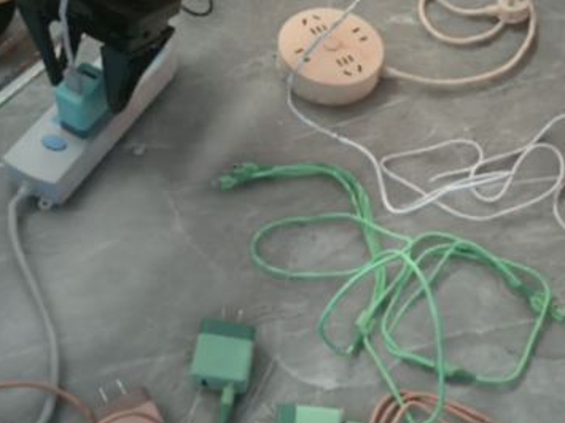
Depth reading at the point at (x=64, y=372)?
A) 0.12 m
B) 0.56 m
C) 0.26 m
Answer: B) 0.56 m
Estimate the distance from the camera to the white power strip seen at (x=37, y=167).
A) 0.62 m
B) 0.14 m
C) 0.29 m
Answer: A) 0.62 m
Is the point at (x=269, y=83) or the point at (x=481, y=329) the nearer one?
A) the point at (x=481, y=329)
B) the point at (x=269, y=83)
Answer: A) the point at (x=481, y=329)
